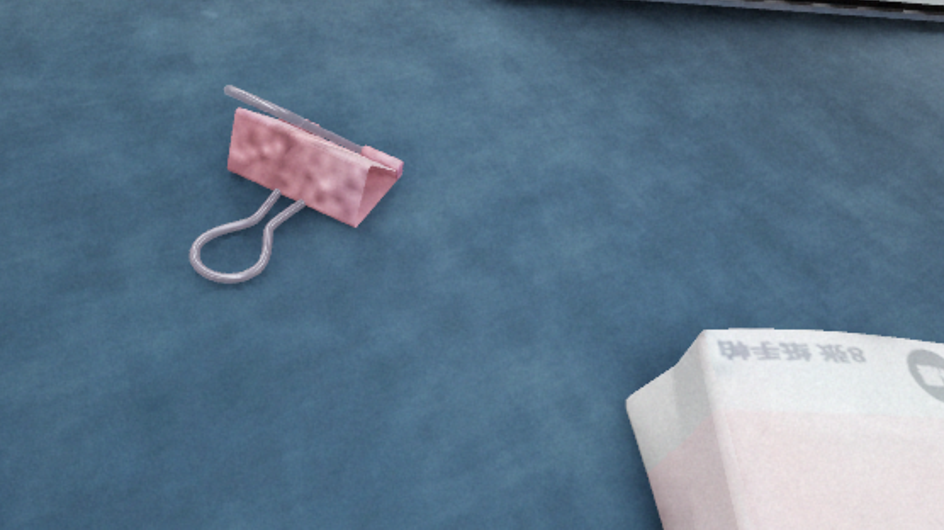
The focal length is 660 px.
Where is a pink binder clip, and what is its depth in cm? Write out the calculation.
Pixel: (304, 158)
Endpoints: (246, 280), (316, 124)
Size in the image = sqrt((316 - 246)**2 + (280 - 124)**2) = 171 px
Actual size ~ 3.3 cm
Distance from the camera = focal length * actual size / size in the image = 660 * 3.3 / 171 = 12.7 cm
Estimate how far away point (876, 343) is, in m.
0.11
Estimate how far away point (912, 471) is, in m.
0.09
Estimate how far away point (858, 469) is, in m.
0.09
